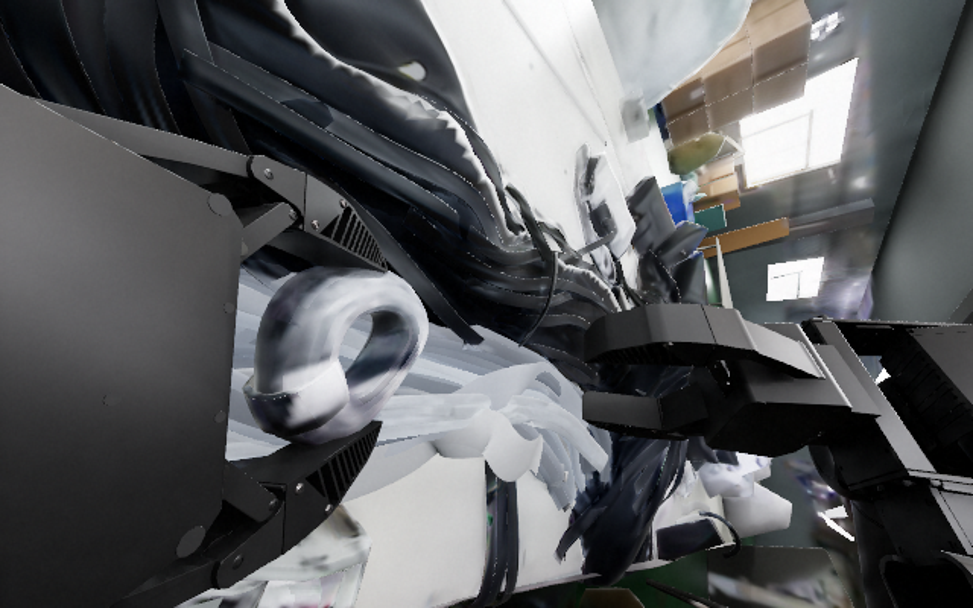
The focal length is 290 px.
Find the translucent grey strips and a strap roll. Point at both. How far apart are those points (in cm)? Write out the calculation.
Translucent grey strips: pixel (418, 412), depth: about 29.5 cm
Strap roll: pixel (304, 379), depth: about 11.8 cm
Gap in the image plane: about 8.1 cm
Depth gap = 29.5 - 11.8 = 17.7 cm
Total distance = sqrt(gap in the image plane^2 + depth gap^2) = sqrt(8.1^2 + 17.7^2) = 19.5 cm
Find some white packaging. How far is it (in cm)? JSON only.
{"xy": [598, 190], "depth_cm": 80.7}
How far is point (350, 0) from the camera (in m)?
0.270
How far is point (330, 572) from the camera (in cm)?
20.1
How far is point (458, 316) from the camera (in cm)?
34.3
